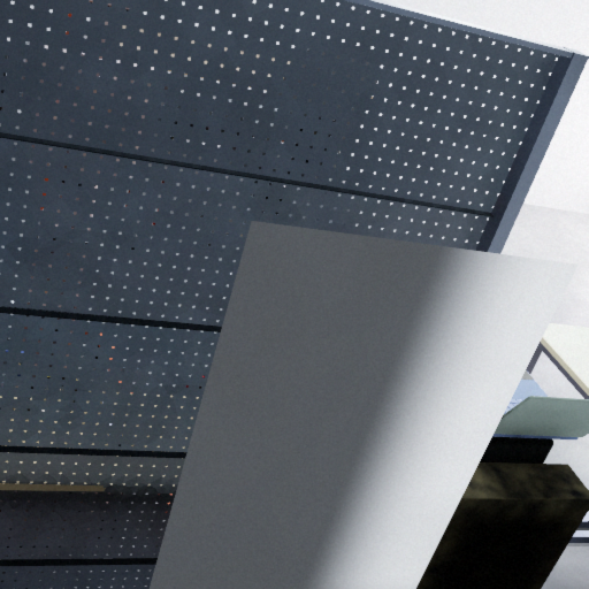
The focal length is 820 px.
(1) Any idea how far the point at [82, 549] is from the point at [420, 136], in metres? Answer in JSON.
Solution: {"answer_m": 1.07}
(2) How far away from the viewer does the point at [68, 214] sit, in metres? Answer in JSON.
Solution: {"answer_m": 1.29}
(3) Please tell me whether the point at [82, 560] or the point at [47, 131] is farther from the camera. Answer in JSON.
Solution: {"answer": "point at [82, 560]"}
